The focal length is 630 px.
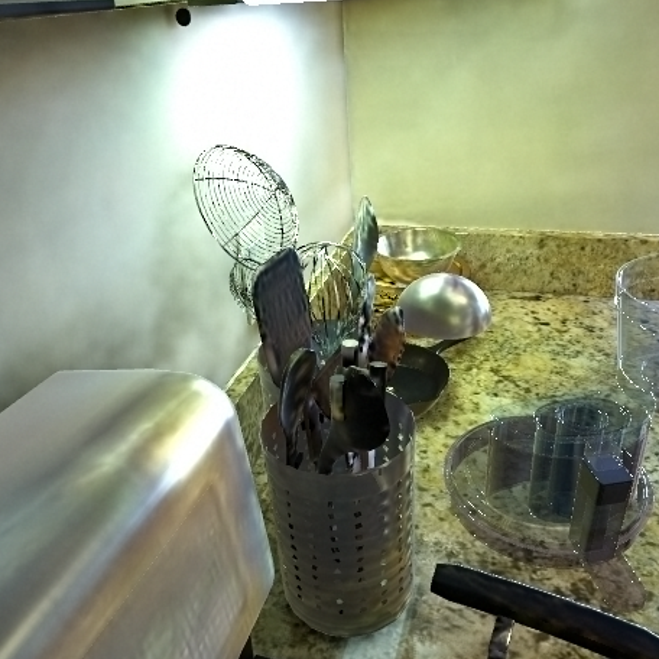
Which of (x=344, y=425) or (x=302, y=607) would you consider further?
(x=302, y=607)

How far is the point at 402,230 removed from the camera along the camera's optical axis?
3.314 feet

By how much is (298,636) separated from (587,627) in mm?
252

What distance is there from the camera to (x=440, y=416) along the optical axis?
79.0 centimetres

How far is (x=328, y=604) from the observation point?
50.7cm

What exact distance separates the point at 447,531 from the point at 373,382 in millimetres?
345

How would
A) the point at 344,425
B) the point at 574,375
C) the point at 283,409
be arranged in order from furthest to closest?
the point at 574,375 > the point at 283,409 > the point at 344,425

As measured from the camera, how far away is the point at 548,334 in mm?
951

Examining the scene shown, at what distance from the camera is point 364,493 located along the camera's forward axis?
45.1cm

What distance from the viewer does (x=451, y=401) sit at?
0.82 meters

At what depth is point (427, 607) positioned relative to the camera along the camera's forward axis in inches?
21.66

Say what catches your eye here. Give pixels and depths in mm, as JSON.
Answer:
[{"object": "steel utensil holder", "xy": [395, 591], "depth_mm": 518}, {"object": "large pan", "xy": [520, 606], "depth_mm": 394}, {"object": "dark spatula", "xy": [276, 315], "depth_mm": 473}, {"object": "dark serving spoon", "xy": [299, 369], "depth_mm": 438}, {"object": "clear food processor lid", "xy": [533, 528], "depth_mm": 574}]

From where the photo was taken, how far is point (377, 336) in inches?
20.70

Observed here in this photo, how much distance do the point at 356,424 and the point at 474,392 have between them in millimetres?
508

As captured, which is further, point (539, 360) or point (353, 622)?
point (539, 360)

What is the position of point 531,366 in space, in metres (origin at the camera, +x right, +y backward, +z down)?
(0.278, -0.878, 0.051)

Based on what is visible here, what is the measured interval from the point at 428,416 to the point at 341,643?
32.8 cm

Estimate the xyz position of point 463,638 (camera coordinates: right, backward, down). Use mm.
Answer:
(111, -523, 256)
